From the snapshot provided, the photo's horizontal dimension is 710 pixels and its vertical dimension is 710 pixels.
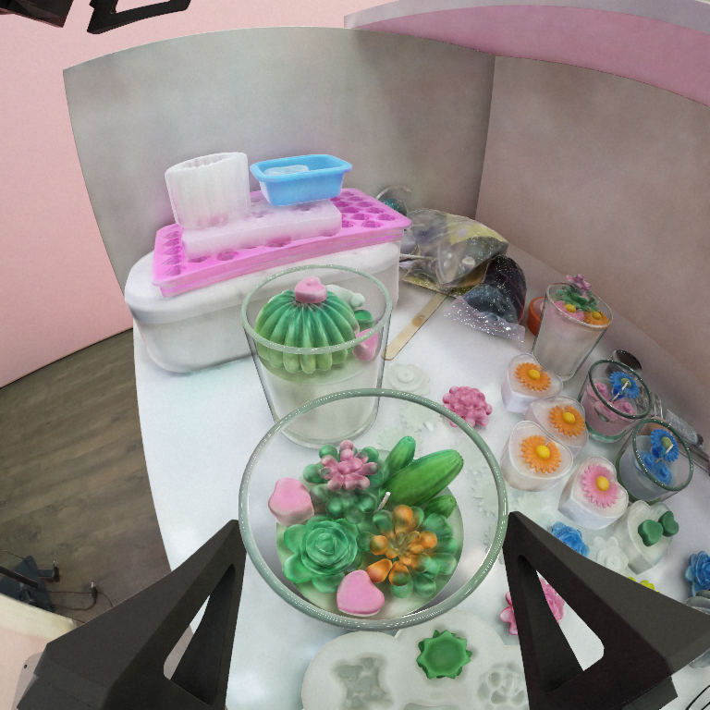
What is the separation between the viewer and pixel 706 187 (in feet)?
0.60

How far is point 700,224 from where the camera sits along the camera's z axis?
0.677ft

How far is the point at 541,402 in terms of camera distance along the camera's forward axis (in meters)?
0.22

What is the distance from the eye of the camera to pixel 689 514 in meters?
0.16

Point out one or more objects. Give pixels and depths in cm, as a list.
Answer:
- translucent rectangular silicone mold [266, 227]: 23.0 cm
- heart candle [531, 471]: 18.2 cm

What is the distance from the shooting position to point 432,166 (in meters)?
0.40

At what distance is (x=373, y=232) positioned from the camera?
255 millimetres

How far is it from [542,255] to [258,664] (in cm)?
49.9

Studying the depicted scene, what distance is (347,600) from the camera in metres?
0.10

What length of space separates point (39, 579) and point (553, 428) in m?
1.38

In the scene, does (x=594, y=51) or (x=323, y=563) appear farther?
(x=594, y=51)

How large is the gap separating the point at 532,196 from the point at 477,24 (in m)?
0.25

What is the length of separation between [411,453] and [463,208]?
1.450 feet

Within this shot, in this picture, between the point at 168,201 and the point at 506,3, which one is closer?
the point at 506,3

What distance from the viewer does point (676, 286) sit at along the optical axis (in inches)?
10.03

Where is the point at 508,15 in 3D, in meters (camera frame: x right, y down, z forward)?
(0.101, -0.224, 0.139)

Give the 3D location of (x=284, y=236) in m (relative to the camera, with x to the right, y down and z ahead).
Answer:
(-0.050, -0.084, 0.238)

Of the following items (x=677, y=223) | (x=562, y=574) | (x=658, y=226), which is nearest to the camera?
(x=562, y=574)
